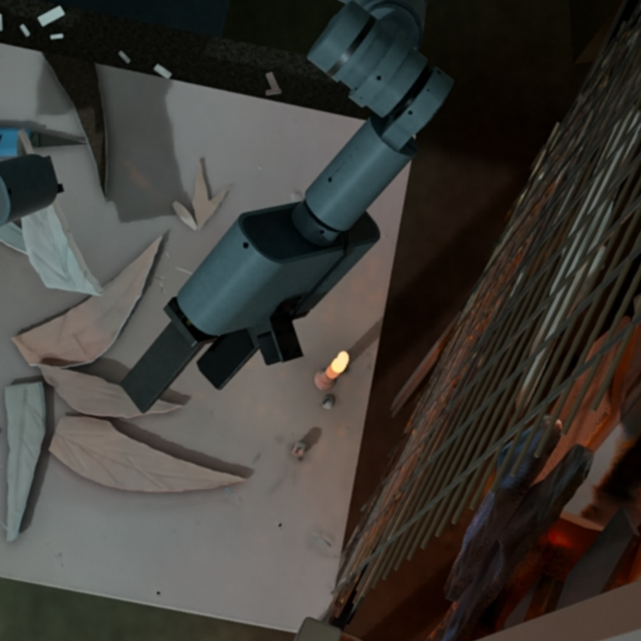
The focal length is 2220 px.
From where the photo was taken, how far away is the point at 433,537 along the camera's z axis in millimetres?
2717

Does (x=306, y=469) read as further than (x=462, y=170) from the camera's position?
No

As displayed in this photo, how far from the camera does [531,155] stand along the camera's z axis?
2841 millimetres

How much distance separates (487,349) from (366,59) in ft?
0.765

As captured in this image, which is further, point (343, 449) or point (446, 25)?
point (446, 25)

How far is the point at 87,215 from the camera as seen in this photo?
1995mm

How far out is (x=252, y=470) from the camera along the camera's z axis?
6.447ft

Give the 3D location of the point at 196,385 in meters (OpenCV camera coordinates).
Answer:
(-0.110, 0.058, 1.975)

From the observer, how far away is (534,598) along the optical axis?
200.0 centimetres

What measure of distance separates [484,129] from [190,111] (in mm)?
876

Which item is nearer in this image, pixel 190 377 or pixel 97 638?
pixel 190 377

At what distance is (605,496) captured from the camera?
2.338 metres

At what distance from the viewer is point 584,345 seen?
2.796 m

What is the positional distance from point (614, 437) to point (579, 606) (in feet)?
3.496

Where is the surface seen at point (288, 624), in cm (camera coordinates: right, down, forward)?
(-2.8, 26.6, 194.0)

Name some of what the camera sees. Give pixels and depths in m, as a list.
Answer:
- leaf-shaped cutout (57, 254): 1.876 m
- orange-brown leaf-shaped fragment (91, 445): 1.940 m
- long pinkish-orange leaf (52, 348): 1.954 m

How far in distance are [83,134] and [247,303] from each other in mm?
484

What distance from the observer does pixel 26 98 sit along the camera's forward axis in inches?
79.17
